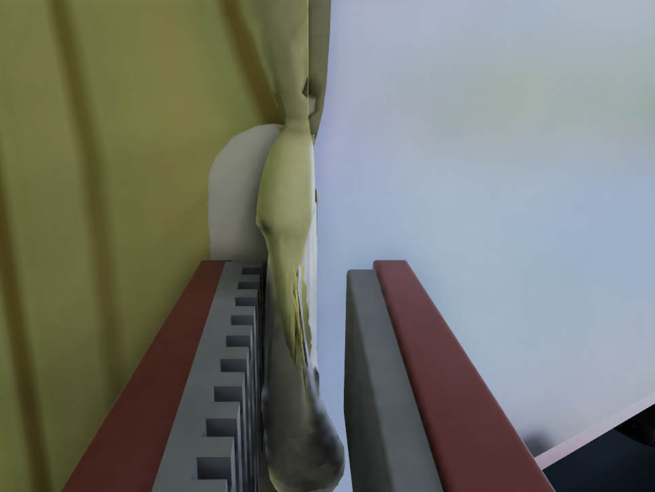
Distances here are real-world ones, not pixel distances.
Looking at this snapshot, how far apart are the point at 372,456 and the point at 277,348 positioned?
0.74 inches

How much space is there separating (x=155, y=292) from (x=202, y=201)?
1.3 centimetres

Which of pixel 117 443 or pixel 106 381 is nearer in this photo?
pixel 117 443

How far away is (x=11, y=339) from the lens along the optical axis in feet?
0.266

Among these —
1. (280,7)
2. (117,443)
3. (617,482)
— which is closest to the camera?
(117,443)

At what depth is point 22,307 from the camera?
0.079 metres

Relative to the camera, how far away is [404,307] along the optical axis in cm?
6.0

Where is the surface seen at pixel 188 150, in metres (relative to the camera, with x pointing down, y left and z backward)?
(-0.010, 0.015, -0.070)

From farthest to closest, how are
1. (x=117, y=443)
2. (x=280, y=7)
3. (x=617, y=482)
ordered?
(x=617, y=482) > (x=280, y=7) > (x=117, y=443)

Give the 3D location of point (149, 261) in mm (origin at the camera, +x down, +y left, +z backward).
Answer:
(2, 21, -75)

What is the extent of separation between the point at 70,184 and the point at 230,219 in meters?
0.019

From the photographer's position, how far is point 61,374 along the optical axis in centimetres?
8.1

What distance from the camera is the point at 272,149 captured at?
64 millimetres

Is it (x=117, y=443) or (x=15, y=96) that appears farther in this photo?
(x=15, y=96)

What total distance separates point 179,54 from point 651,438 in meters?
0.912

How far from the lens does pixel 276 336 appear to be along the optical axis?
6.2 centimetres

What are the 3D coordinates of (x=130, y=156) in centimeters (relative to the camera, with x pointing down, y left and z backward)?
(-1.0, 2.2, -7.1)

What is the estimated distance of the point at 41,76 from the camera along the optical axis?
0.070 m

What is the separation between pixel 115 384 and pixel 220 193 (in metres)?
0.029

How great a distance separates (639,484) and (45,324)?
116.9cm

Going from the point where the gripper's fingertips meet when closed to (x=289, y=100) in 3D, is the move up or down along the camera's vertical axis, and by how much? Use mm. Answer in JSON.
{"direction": "up", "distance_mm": 26}

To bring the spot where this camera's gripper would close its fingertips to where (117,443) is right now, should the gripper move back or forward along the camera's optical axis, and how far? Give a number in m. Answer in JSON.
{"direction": "back", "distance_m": 0.035}

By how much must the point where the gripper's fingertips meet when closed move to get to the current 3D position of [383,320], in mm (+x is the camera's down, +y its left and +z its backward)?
(-4, -8, 16)

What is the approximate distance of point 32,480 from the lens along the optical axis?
0.288 ft

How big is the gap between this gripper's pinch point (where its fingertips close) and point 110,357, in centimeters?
2.5

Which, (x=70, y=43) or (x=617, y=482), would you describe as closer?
(x=70, y=43)

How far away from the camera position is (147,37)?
67 mm
